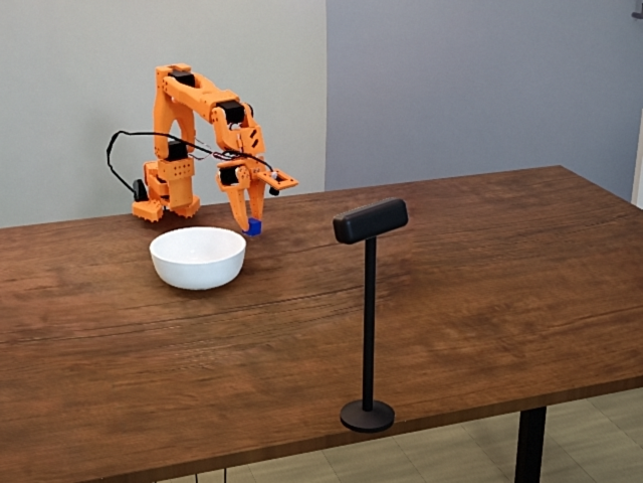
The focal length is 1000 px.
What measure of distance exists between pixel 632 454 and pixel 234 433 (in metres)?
1.547

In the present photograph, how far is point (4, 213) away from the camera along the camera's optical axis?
2.157 m

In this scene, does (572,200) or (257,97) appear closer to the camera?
(572,200)

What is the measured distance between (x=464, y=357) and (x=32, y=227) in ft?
2.567

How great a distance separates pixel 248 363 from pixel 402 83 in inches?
50.59

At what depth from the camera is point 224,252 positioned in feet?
4.843

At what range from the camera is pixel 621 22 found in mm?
2491

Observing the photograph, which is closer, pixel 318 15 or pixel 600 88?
pixel 318 15

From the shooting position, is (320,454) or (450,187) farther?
(320,454)

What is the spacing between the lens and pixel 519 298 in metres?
1.381

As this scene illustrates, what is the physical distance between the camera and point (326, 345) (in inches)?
49.34

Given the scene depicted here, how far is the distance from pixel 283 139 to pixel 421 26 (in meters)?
0.412

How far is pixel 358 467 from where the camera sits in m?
2.300

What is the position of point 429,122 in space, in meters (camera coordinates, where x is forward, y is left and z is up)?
(2.413, -0.260, 0.287)

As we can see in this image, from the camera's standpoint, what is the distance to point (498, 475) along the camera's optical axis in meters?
2.270

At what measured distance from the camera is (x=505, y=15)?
2.379m

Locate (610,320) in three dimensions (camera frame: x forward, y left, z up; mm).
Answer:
(1318, -380, -104)

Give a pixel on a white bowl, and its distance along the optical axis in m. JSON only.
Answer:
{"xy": [193, 261], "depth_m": 1.478}
